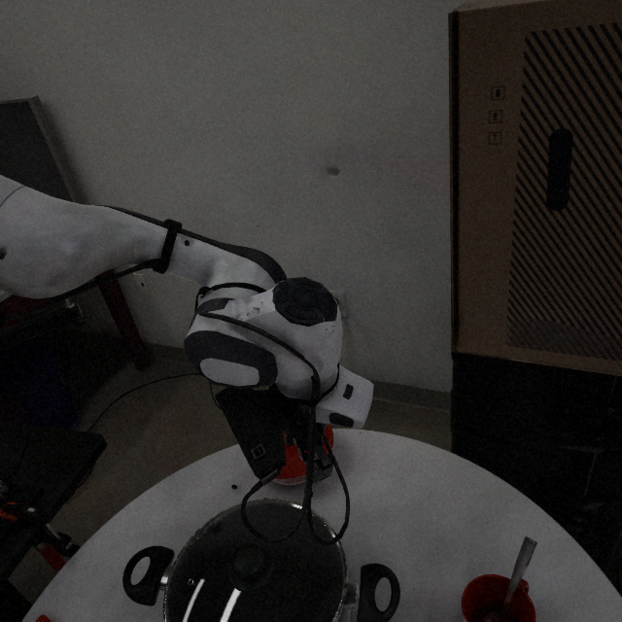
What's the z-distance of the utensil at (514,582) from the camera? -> Depth: 65.7 cm.
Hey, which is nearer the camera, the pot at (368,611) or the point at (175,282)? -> That's the pot at (368,611).
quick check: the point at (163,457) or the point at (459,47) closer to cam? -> It looks like the point at (459,47) is nearer.
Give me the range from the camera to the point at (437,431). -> About 192.3 cm.
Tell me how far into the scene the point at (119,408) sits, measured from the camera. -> I'd say 232.9 cm.
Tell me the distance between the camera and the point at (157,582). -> The camera is 72.1 cm from the point at (157,582).
